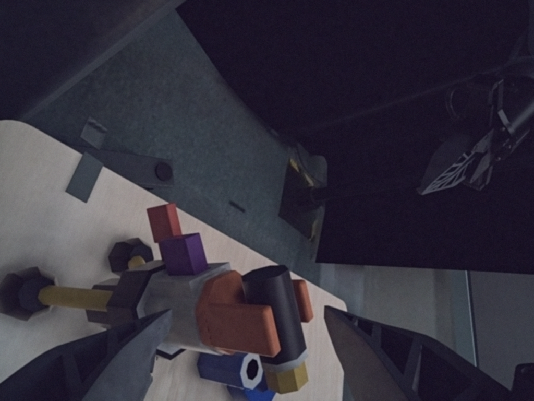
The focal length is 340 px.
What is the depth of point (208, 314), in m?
0.164
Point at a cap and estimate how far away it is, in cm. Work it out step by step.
Position in the image: (282, 379)
Endpoints: (267, 384), (307, 374)
Apparent span = √((307 - 267)² + (384 - 374)²) = 41 px
Real span ≈ 2.0 cm
Distance from the camera = focal length · real span / apparent span = 340 · 2.0 / 41 = 16.6 cm
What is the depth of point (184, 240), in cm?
18.5
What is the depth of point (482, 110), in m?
0.336
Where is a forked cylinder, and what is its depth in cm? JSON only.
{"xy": [269, 313], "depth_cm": 14.6}
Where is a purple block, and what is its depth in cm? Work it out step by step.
Position in the image: (185, 258)
Endpoints: (178, 234), (189, 275)
Apparent span = √((189 - 178)² + (275 - 234)²) = 42 px
Real span ≈ 2.5 cm
Distance from the camera = focal length · real span / apparent span = 340 · 2.5 / 42 = 20.2 cm
